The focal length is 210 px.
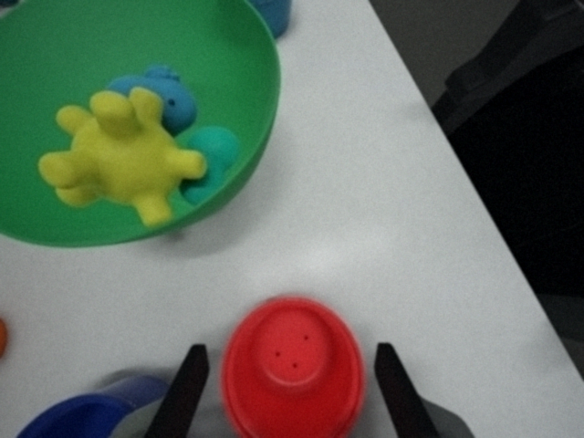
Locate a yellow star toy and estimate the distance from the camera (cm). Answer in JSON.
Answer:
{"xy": [145, 165], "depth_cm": 10.2}

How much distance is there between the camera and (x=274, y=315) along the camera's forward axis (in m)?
0.14

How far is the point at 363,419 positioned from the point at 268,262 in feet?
0.38

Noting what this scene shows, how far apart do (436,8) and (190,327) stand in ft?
5.71

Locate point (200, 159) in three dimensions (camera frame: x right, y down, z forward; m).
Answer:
(-0.051, -0.033, 0.114)

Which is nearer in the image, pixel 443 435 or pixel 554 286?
pixel 443 435

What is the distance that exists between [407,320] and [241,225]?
13.6cm

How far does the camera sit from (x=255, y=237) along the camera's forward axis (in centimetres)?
15.7

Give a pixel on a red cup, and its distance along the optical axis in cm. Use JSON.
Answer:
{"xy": [273, 357], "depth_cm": 13.6}

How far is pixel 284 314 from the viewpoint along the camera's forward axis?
14.2 cm

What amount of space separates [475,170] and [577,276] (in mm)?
320

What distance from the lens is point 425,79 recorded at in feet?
3.23

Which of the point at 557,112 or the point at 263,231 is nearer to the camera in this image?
the point at 263,231

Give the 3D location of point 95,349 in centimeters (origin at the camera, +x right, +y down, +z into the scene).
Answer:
(-13.3, 8.8, 14.0)

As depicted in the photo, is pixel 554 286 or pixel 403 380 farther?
pixel 554 286

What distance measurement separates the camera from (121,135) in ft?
0.31

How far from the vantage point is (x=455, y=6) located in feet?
3.60

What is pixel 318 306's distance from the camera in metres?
0.11

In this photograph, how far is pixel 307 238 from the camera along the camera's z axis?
6.16 inches
